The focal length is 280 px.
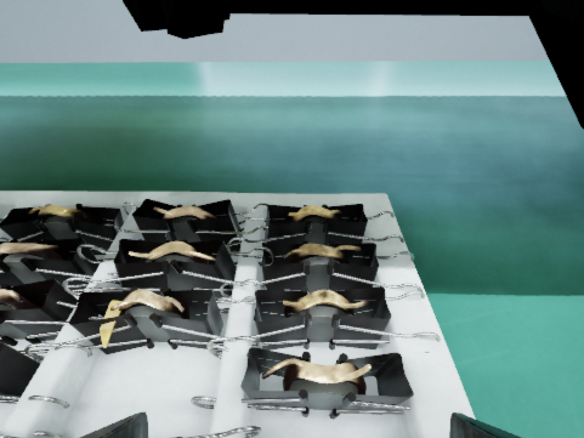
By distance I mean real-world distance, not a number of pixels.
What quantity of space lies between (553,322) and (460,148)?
0.26 m

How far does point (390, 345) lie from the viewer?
160 mm

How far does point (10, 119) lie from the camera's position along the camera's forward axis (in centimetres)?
47.6

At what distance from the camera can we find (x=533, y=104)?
1.689 feet

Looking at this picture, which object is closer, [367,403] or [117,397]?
[367,403]

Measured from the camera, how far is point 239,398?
0.431 feet

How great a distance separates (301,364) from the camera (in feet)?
0.42

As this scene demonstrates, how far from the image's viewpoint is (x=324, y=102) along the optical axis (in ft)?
1.72

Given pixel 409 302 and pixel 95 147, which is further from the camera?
pixel 95 147

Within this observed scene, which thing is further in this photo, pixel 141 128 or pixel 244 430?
pixel 141 128

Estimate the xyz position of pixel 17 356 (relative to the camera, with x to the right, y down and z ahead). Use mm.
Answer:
(-150, 76, 140)

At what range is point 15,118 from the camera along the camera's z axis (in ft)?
1.57

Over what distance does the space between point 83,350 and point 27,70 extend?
822mm

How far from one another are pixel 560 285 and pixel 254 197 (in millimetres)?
275

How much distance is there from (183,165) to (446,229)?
324mm

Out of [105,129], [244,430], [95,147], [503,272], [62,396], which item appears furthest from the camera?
[105,129]

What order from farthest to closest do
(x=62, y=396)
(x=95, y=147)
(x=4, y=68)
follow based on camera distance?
1. (x=4, y=68)
2. (x=95, y=147)
3. (x=62, y=396)

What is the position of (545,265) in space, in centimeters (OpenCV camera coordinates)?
(23.0, 4.5, 25.3)

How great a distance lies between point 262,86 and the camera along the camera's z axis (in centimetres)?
58.4

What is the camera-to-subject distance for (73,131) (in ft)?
1.46

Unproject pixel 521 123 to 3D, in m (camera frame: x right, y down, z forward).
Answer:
(0.362, -0.146, 0.463)

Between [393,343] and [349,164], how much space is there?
0.26 meters

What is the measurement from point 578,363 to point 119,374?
1.018ft
